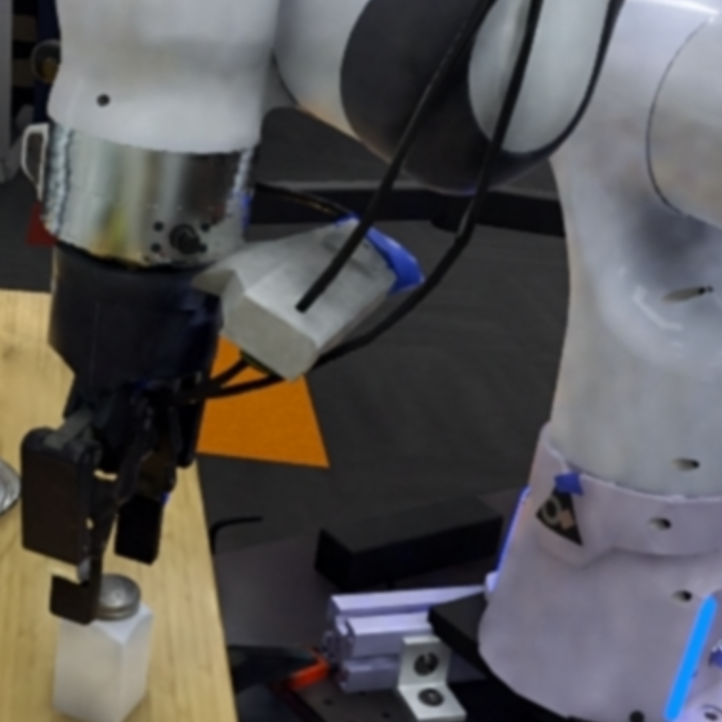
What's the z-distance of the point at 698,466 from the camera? Around 0.767m.
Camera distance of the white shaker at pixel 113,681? 0.682m.
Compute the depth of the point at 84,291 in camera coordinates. Roughly 0.595m.
